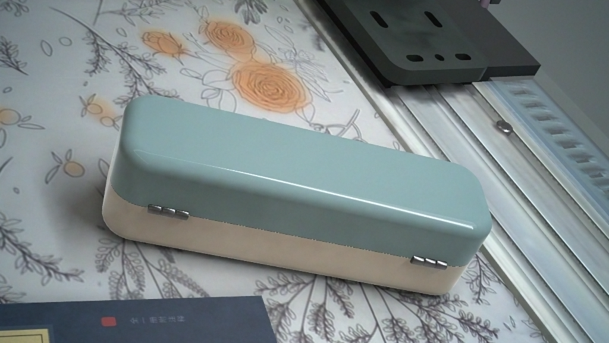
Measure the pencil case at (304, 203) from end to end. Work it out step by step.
Physical size ~ 14.3 cm
Edge pixels: (111, 159), (482, 244)
Apparent size = sqrt((482 - 111)**2 + (244 - 159)**2) = 381 px
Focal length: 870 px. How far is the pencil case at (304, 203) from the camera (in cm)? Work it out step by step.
Distance = focal length * physical size / apparent size = 870 * 14.3 / 381 = 32.7 cm
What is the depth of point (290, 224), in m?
0.321
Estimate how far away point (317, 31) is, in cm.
49.4
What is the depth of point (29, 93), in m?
0.367
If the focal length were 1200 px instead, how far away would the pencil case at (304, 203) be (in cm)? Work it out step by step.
Distance = focal length * physical size / apparent size = 1200 * 14.3 / 381 = 45.0 cm
